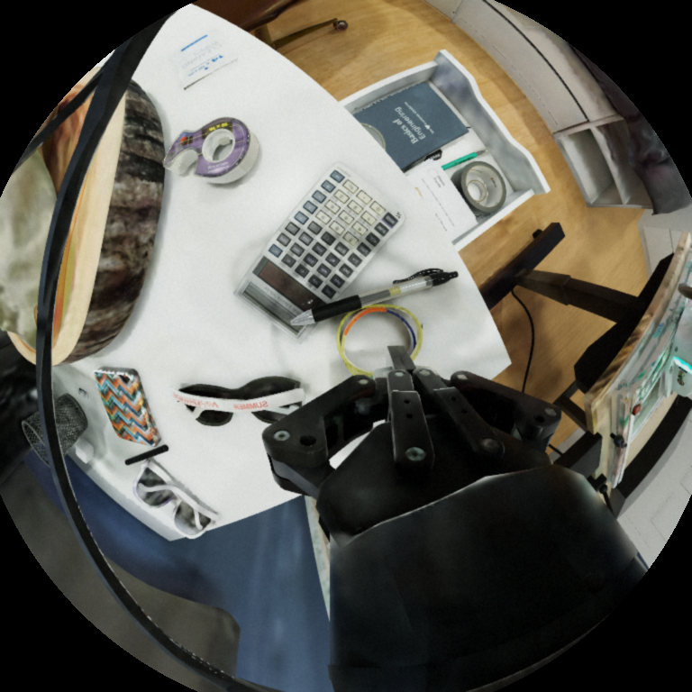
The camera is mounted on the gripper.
- the point at (260, 522) camera distance: 26.2 inches
- dist the pen near (338, 309) to the small tape dispenser near (234, 166): 5.3 inches
- the pen near (338, 309) distance from viewpoint: 7.5 inches
- the calculator near (319, 240) depth estimate: 7.1 inches
- camera range to the small tape dispenser near (234, 166): 5.7 inches
- measured depth of the point at (250, 332): 8.6 inches
- the point at (208, 459) to the calculator near (319, 240) straight line: 11.2 inches
- estimated depth of the point at (241, 113): 5.7 inches
